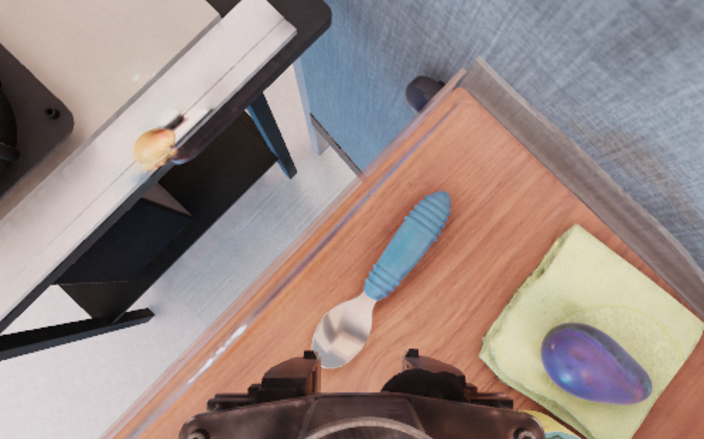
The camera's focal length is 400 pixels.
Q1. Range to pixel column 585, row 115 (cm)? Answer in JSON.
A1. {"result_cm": 23.1}

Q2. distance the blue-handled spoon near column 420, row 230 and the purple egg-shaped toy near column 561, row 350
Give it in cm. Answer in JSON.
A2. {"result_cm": 10.4}

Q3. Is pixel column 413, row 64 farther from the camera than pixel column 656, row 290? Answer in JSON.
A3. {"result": true}

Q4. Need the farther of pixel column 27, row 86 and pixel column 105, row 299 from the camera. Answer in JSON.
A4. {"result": "pixel column 105, row 299"}

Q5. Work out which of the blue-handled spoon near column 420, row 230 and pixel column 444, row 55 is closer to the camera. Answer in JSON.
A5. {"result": "blue-handled spoon near column 420, row 230"}

